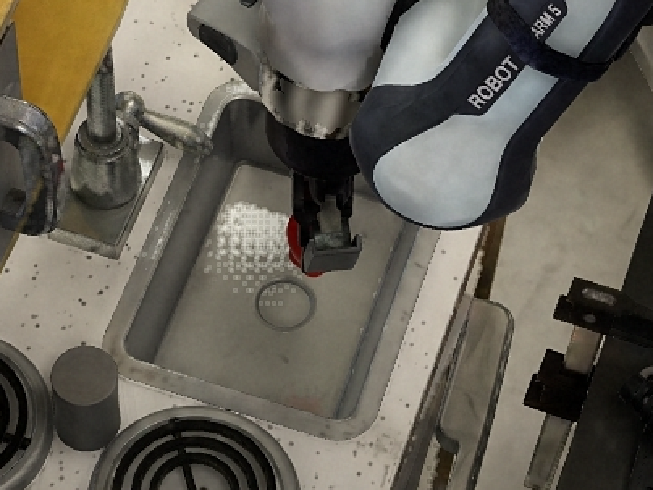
### How far does the tap lever at (164,125) lie from the point of view of this shot, in m? Leave out the unit.
1.64

### What's the distance from my viewpoint to the grey cylinder at (89,387), in m? Leave out the unit.
1.51

### Can you tell how far point (191,26) is from the camera, in m? Leave out the unit.
1.42

